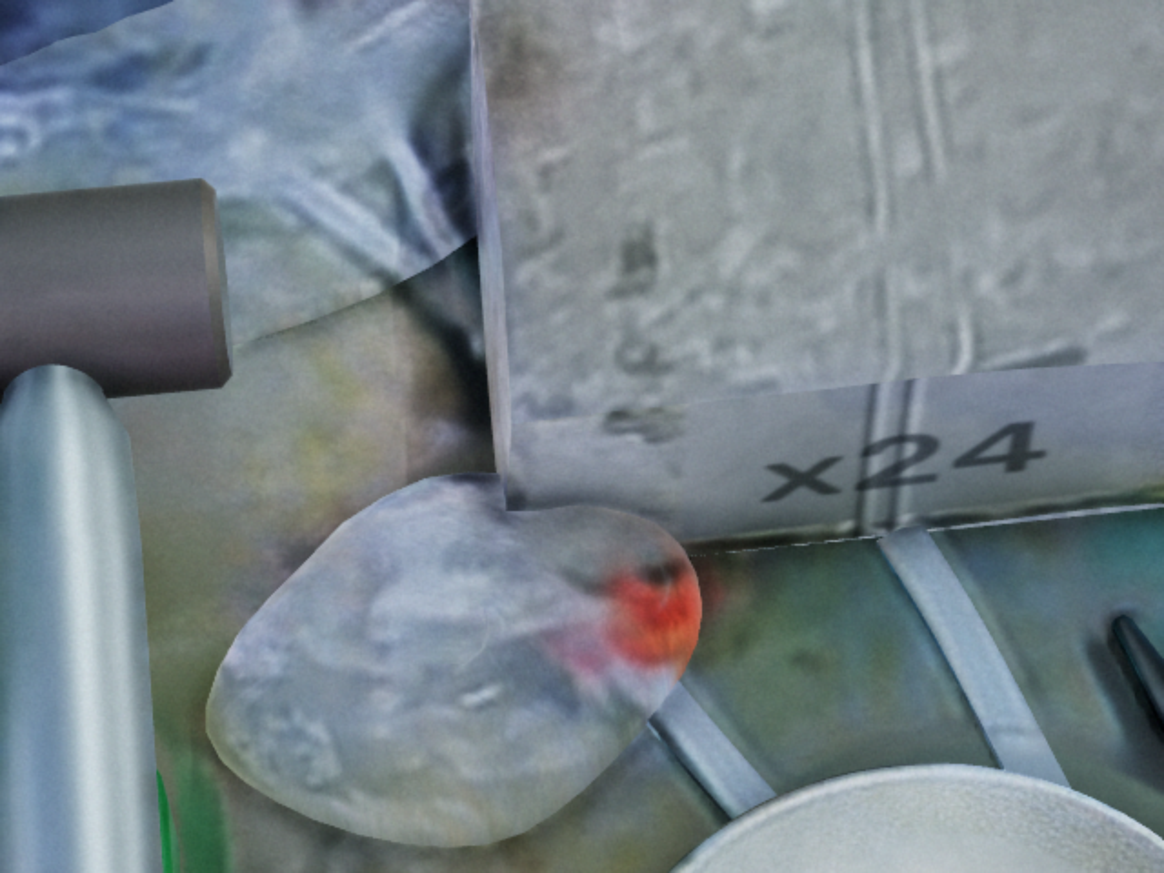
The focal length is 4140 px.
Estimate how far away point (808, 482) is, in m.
0.726
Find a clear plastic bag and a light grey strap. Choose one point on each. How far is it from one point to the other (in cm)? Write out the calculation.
Clear plastic bag: pixel (371, 664), depth ≈ 70.0 cm
Light grey strap: pixel (963, 624), depth ≈ 73.8 cm
Gap in the image plane ≈ 10.4 cm
Depth gap = 73.8 - 70.0 = 3.8 cm
Total distance = sqrt(gap in the image plane^2 + depth gap^2) = sqrt(10.4^2 + 3.8^2) = 11.1 cm
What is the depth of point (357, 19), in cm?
78.5
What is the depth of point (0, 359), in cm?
41.2
